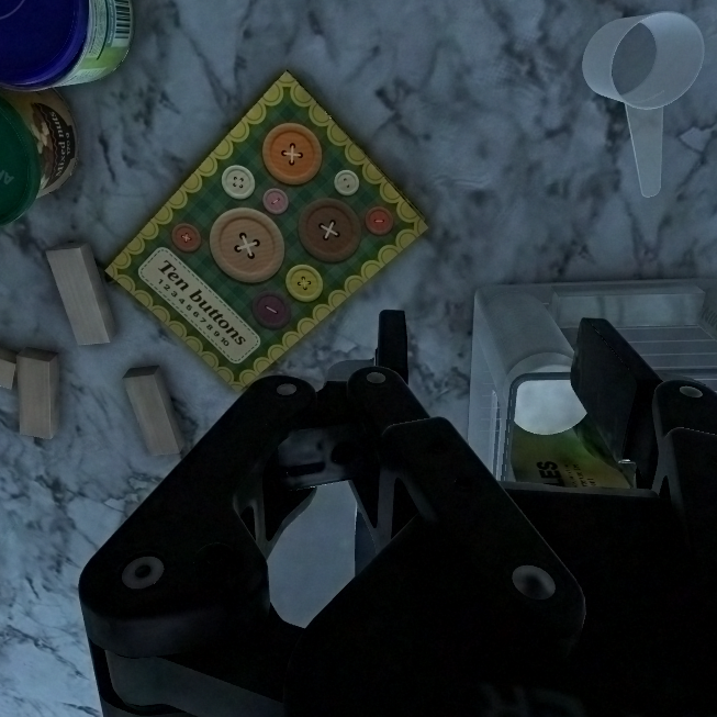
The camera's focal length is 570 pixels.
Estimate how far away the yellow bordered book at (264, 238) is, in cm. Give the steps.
Real span ≈ 13.1 cm
Edges: (195, 169), (334, 308)
Span in pixels = sqrt((334 - 195)^2 + (308 - 169)^2) = 197 px
Depth = focal length * real span / span in pixels = 570 * 13.1 / 197 = 37.9 cm
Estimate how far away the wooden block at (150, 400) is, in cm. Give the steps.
Real span ≈ 7.6 cm
Edges: (139, 367), (168, 453)
Span in pixels = sqrt((168 - 139)^2 + (453 - 367)^2) = 91 px
Depth = focal length * real span / span in pixels = 570 * 7.6 / 91 = 47.6 cm
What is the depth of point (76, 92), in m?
0.366
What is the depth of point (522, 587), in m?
0.066
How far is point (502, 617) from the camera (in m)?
0.064
